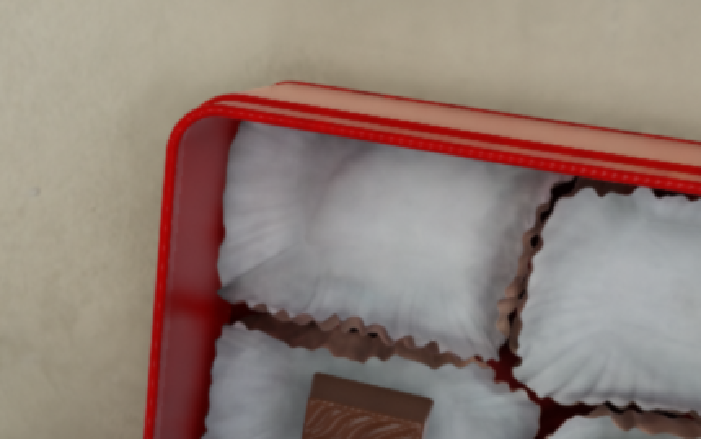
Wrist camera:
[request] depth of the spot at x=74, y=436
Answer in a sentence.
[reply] The camera is separated from the spot at x=74, y=436 by 249 millimeters.
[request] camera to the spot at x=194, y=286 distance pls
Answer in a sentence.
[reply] The camera sees the spot at x=194, y=286 at a depth of 192 millimeters.
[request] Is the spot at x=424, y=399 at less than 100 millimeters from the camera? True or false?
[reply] False.
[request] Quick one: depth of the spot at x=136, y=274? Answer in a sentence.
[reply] From the viewpoint of this photo, the spot at x=136, y=274 is 233 millimeters away.
